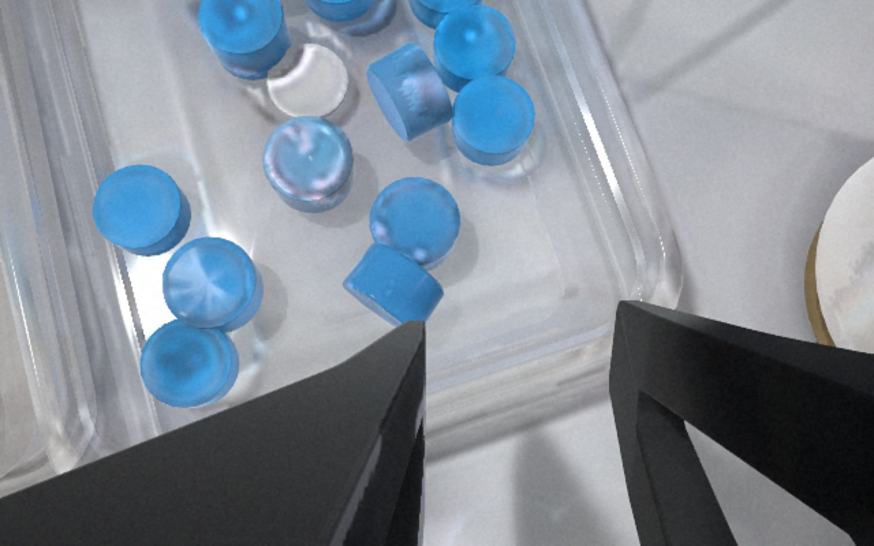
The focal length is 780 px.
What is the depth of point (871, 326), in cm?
15.2
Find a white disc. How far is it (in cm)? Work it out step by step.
Pixel: (298, 73)
Edge pixels: (266, 81), (348, 81)
Apparent size = 348 - 266 = 82 px
Actual size ≈ 1.9 cm
Depth = focal length * actual size / apparent size = 780 * 1.9 / 82 = 18.1 cm
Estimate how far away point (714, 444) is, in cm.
17.4
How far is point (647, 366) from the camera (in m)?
0.091
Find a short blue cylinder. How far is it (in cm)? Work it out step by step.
Pixel: (185, 377)
Edge pixels: (142, 354), (236, 378)
Apparent size = sqrt((236 - 142)^2 + (378 - 354)^2) = 97 px
Actual size ≈ 2.0 cm
Depth = focal length * actual size / apparent size = 780 * 2.0 / 97 = 16.1 cm
